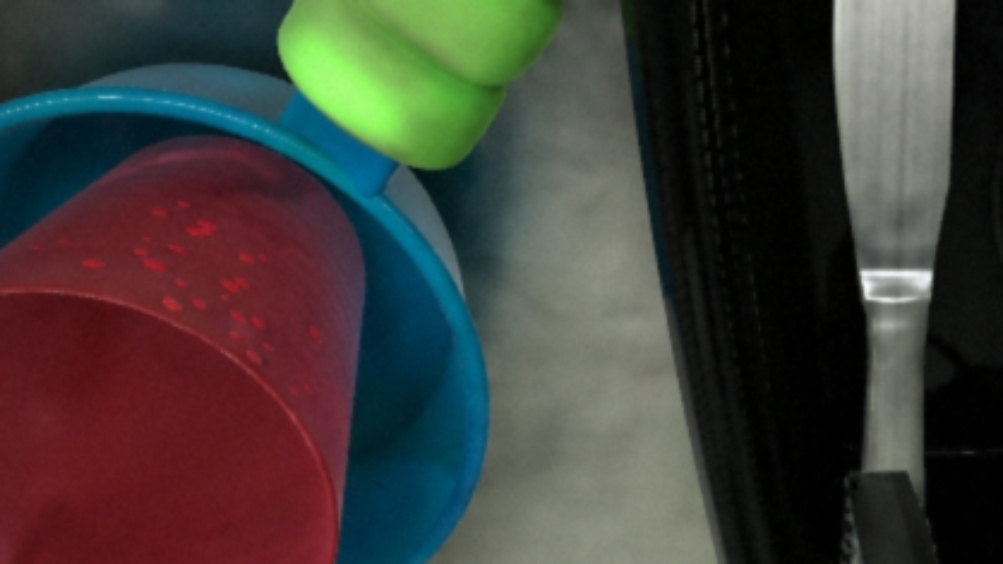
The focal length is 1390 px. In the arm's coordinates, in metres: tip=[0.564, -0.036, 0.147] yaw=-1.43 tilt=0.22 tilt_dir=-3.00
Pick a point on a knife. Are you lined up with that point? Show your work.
Knife: pixel (901, 51)
Spot straight below the gripper: (906, 213)
Error right in the image ≈ -0.002 m
Error up in the image ≈ 0.027 m
Image right, in the arm's axes = (cos(yaw), sin(yaw)) = (cos(-1.43), sin(-1.43)) = (0.140, -0.990)
Image up, in the arm's axes = (-sin(yaw), cos(yaw)) = (0.990, 0.140)
Move = error right × image right + error up × image up = -0.002 × (0.140, -0.990) + 0.027 × (0.990, 0.140) = (0.026, 0.006) m
Goal = tip + move = (0.564, -0.036) + (0.026, 0.006) = (0.590, -0.030) m
Length of the move = √(0.026² + 0.006²) = 0.027 m
Lined up (within 0.02 m)? 0.027 ≥ 0.02, so no
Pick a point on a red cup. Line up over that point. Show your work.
Red cup: pixel (89, 428)
Spot straight below the gripper: (906, 213)
Error right in the image ≈ -0.156 m
Error up in the image ≈ -0.044 m
Image right, in the arm's axes = (cos(yaw), sin(yaw)) = (cos(-1.43), sin(-1.43)) = (0.140, -0.990)
Image up, in the arm's axes = (-sin(yaw), cos(yaw)) = (0.990, 0.140)
Move = error right × image right + error up × image up = -0.156 × (0.140, -0.990) + (-0.044) × (0.990, 0.140) = (-0.065, 0.148) m
Goal = tip + move = (0.564, -0.036) + (-0.065, 0.148) = (0.499, 0.112) m
Length of the move = √((-0.065)² + 0.148²) = 0.162 m
Lined up before the move (within 0.02 m)? 0.162 ≥ 0.02, so no
